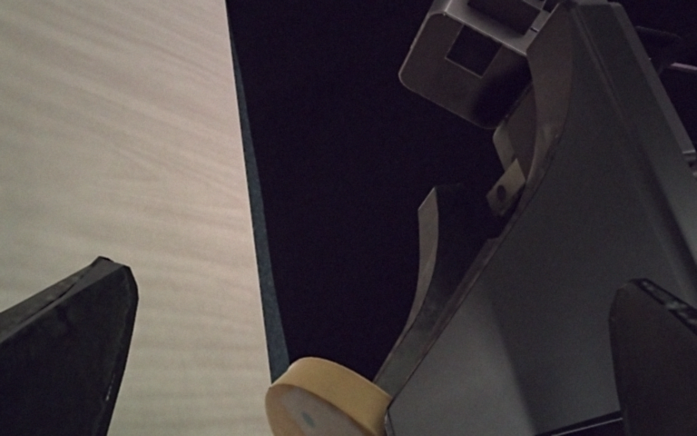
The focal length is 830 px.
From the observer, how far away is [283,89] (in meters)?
1.221

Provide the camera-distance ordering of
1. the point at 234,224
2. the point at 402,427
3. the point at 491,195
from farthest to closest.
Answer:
the point at 234,224 > the point at 491,195 > the point at 402,427

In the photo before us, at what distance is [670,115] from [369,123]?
949 mm

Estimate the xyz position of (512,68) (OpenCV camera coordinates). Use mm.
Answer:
(54, -49, 274)

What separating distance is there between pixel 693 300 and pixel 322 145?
3.311 ft

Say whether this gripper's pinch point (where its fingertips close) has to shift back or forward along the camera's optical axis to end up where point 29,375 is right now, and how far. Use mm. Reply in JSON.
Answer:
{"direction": "back", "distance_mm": 34}

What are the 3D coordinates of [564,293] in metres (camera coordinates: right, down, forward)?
(0.047, 0.016, 0.181)

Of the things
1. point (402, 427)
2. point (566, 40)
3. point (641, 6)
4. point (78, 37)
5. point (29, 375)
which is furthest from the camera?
point (641, 6)

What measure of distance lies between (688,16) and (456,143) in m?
0.308

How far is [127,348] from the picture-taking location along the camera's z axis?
0.493 feet

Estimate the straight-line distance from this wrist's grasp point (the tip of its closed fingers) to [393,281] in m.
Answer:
0.947

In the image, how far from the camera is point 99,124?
423mm

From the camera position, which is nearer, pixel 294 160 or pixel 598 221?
pixel 598 221

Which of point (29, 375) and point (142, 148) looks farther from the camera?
point (142, 148)

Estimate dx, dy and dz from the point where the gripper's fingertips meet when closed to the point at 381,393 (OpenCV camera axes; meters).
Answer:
(0.004, 0.029, 0.034)

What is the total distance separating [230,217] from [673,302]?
1.269ft

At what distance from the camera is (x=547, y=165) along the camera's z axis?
194mm

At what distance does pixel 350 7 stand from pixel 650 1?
44.1 cm

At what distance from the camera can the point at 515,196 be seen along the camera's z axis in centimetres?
28.2

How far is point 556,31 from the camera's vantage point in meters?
0.212

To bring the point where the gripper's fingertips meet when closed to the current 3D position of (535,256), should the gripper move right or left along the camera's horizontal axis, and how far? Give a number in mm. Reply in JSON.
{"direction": "right", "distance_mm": 38}

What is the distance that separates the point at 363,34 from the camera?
1190 mm

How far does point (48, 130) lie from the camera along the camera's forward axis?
393mm

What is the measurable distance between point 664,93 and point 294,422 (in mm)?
120

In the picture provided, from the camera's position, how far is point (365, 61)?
45.32 inches

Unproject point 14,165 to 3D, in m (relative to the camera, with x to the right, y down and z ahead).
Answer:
(-0.149, -0.023, 0.371)

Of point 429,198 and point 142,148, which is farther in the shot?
point 142,148
